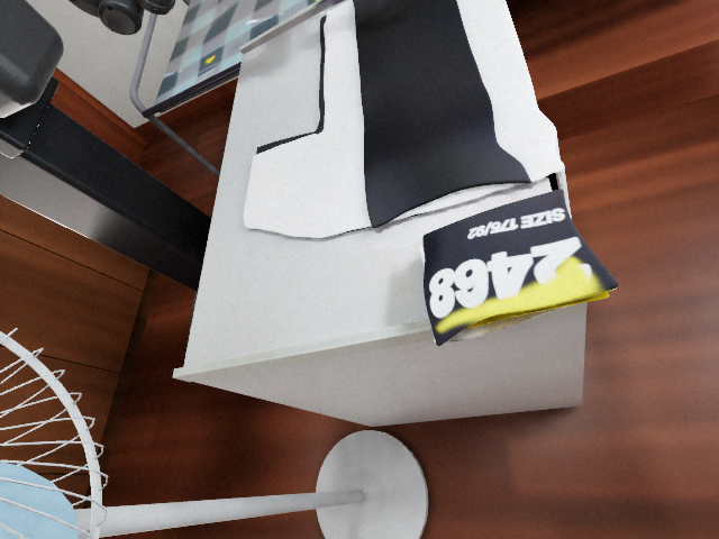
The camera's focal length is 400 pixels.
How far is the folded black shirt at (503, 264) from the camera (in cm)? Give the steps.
Real size ≈ 16.5 cm
Edge pixels: (423, 290), (584, 239)
Size in pixels = √((584 − 423)² + (290 − 239)²) = 169 px
Distance from the camera = focal length × real size / size in pixels = 400 × 16.5 / 169 = 39.1 cm
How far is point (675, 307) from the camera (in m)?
1.000
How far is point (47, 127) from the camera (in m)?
0.771
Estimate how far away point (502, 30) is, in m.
0.632
